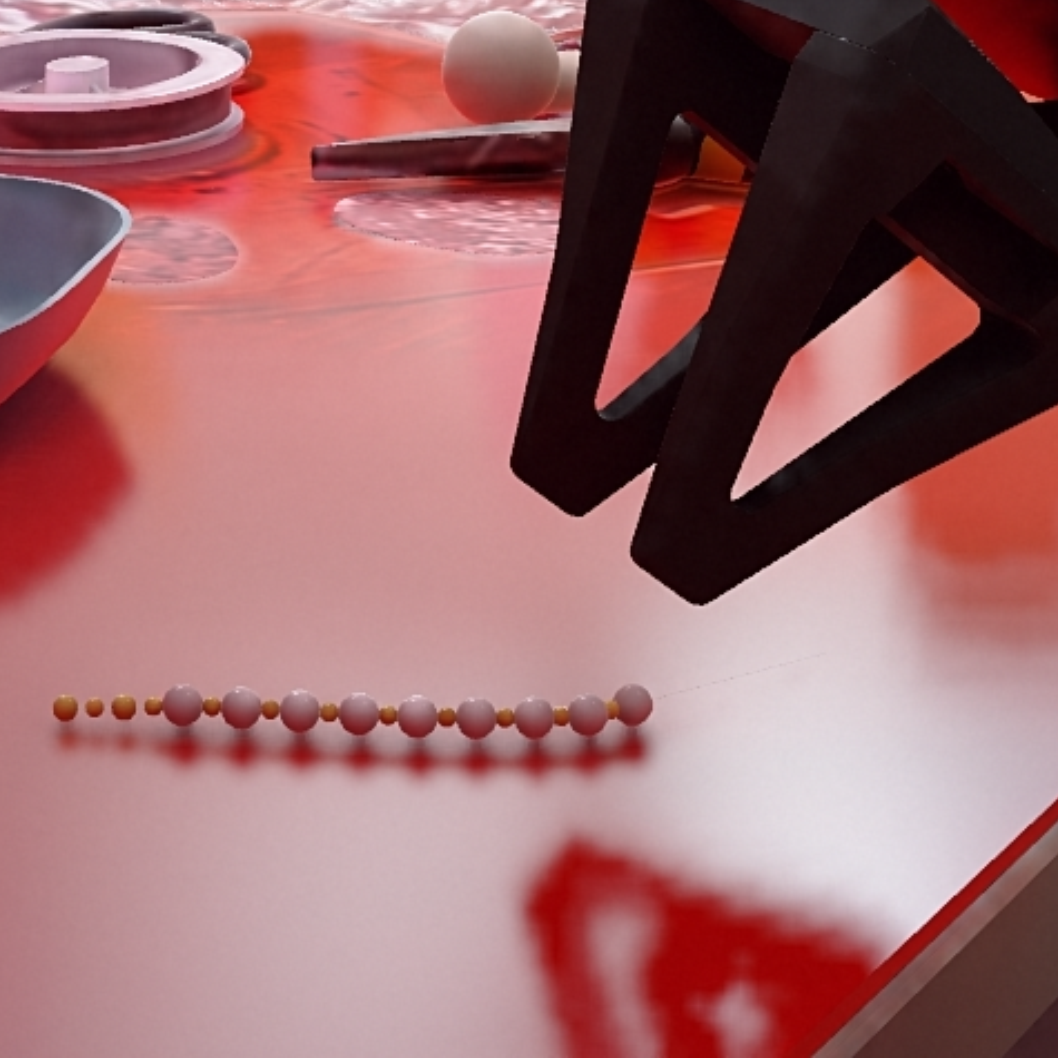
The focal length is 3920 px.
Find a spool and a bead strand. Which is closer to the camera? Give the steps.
Spool: at (45, 125), depth ≈ 89.4 cm
Bead strand: at (582, 716), depth ≈ 56.9 cm
Comparison: 56.9 < 89.4
Closer: bead strand
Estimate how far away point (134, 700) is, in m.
0.58
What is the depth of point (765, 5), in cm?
55.4
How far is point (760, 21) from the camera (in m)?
0.56
